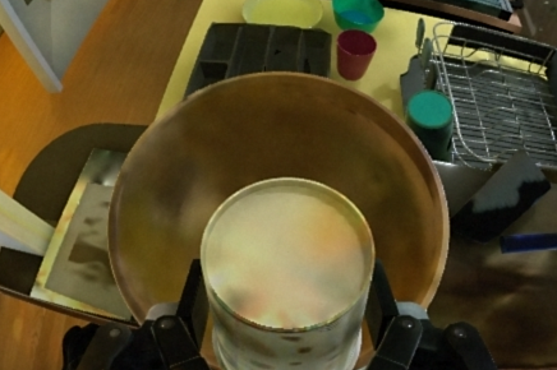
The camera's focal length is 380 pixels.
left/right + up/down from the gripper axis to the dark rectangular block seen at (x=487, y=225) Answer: Right: 23.1 centimetres, down: 9.6 centimetres.
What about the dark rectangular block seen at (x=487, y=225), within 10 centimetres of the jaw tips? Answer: No.
